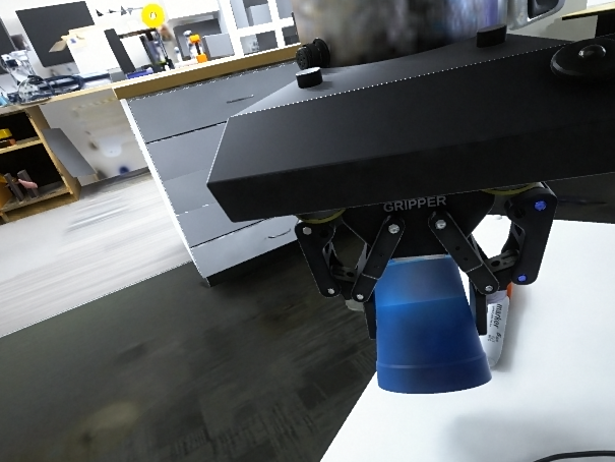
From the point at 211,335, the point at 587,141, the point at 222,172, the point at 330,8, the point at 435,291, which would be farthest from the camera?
the point at 211,335

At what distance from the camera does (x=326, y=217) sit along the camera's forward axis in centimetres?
13.4

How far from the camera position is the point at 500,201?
0.658 ft

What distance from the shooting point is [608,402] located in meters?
0.258

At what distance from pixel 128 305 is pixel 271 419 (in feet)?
3.442

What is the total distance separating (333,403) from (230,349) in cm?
46.4

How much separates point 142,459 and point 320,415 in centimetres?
49.7

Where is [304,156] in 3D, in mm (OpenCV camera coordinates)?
(-1, -21, 109)

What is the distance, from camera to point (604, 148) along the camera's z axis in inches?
3.62

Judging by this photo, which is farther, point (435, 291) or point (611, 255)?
point (611, 255)

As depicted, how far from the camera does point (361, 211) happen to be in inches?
8.30

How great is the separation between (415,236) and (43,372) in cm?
171.3

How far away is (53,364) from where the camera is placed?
1.468 metres

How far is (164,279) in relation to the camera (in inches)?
75.26

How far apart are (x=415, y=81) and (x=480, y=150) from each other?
1.33 inches

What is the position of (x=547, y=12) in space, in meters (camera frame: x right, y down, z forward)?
(0.113, -0.102, 0.178)

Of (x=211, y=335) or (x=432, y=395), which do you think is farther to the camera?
(x=211, y=335)

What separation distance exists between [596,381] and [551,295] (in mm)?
108

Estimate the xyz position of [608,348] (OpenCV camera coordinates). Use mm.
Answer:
(251, 98, 299)

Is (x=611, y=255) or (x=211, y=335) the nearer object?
(x=611, y=255)

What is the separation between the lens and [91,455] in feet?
3.431

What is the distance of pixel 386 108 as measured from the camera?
11.2cm

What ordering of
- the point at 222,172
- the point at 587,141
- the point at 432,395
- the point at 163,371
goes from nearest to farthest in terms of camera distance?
the point at 587,141 < the point at 222,172 < the point at 432,395 < the point at 163,371
